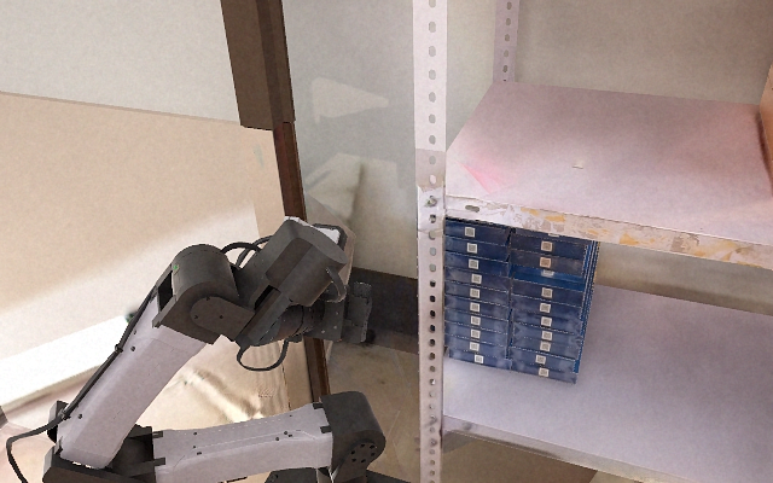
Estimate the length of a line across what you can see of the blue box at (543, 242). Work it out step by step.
Actual size ≈ 10.0 cm
Opposite edges: (510, 237), (584, 250)
Apparent size = √((584 - 510)² + (250 - 237)²) = 75 px
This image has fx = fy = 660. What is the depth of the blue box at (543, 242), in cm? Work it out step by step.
Depth = focal length × actual size / apparent size = 660 × 10.0 / 75 = 88.0 cm
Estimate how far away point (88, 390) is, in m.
0.65
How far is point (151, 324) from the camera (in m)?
0.61
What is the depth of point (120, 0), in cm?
75.6
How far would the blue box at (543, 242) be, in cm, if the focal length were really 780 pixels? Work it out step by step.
Depth = focal length × actual size / apparent size = 780 × 10.0 / 75 = 104.0 cm
